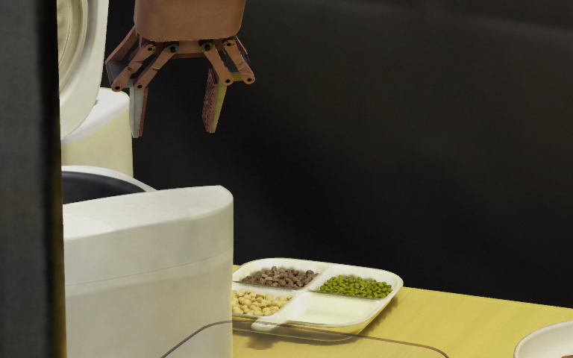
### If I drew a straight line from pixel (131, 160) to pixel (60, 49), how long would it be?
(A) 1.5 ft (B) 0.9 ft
(B) 0.9 ft

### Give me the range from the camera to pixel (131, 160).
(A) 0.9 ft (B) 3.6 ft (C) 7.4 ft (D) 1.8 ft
(C) 7.4 ft

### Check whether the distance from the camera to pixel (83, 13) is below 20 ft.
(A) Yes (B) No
(A) Yes

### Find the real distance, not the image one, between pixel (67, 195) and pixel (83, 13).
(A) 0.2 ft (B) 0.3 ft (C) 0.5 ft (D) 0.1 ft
(C) 0.5 ft

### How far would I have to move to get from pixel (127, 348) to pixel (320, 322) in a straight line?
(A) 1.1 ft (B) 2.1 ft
(A) 1.1 ft

